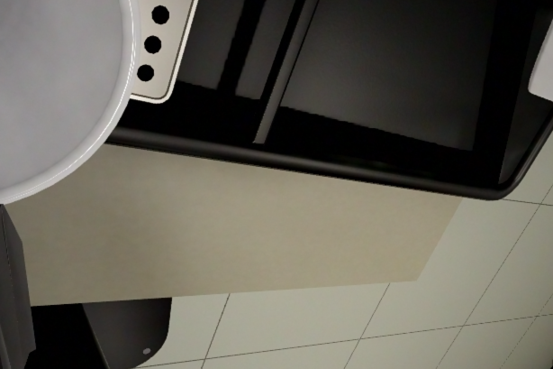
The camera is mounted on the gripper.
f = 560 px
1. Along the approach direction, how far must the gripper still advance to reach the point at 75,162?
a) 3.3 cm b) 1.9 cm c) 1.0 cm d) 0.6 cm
a
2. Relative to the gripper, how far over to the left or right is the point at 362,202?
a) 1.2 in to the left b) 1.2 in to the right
b
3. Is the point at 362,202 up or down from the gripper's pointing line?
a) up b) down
b
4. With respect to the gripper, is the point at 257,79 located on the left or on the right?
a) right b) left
b
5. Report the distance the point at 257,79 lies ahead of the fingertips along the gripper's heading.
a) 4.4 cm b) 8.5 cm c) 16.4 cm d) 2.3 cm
c
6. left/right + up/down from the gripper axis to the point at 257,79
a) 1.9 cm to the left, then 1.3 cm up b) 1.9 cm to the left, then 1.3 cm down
a
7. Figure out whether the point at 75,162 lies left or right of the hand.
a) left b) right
a
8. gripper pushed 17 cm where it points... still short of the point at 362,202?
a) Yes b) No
a
